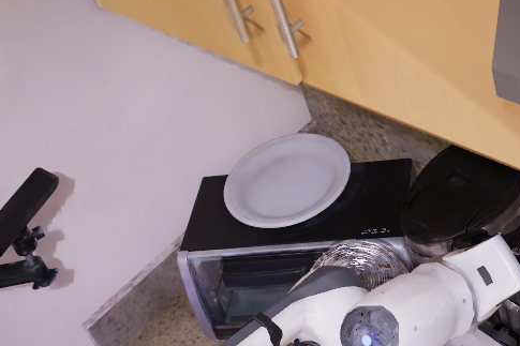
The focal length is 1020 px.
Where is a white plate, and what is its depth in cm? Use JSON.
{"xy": [306, 182], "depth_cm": 172.5}
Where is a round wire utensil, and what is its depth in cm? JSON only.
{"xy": [399, 258], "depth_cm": 145.9}
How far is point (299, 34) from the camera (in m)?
1.237
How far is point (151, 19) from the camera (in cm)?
148.4
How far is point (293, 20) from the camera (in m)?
1.226
